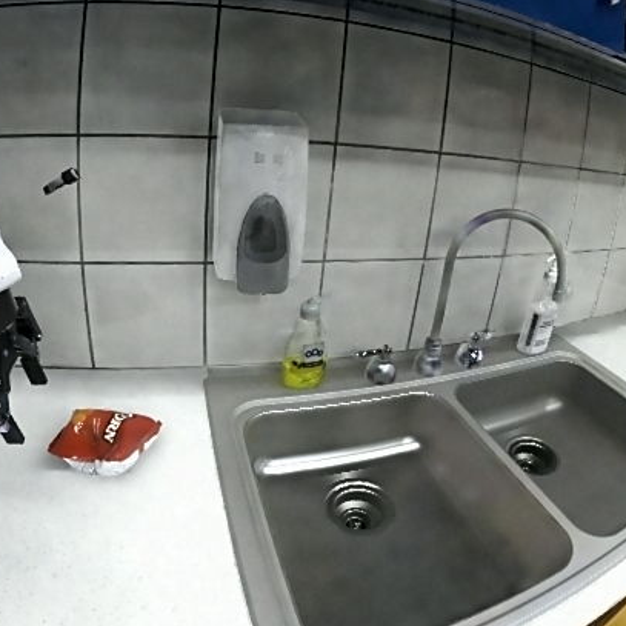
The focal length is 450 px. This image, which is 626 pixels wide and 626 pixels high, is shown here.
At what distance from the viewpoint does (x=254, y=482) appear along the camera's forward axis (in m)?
0.578

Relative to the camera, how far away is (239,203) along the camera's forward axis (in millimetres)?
590

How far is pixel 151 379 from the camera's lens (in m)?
0.745

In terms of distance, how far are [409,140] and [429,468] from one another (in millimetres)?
582

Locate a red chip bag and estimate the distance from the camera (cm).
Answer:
(114,432), 53.2 cm

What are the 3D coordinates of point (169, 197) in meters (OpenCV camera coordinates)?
(-0.218, -0.170, 0.645)

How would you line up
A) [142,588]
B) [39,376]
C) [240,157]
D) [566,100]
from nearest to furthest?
[142,588]
[39,376]
[240,157]
[566,100]

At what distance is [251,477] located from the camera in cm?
58.5

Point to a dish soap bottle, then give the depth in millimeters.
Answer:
(311, 348), 735 millimeters

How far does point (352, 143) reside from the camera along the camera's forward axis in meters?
0.692

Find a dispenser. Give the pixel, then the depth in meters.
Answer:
(265, 233), 0.600 meters

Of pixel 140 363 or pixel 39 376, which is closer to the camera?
pixel 39 376

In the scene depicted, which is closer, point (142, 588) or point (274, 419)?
point (142, 588)

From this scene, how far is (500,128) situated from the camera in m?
0.758

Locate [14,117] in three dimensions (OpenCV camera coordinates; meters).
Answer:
(-0.442, -0.266, 0.515)

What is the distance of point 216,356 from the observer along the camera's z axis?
79.5cm

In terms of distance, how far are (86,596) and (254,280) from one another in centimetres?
45.7

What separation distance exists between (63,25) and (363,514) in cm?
91.0

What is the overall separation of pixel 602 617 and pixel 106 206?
146.8 centimetres

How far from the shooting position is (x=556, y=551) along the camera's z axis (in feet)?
1.661
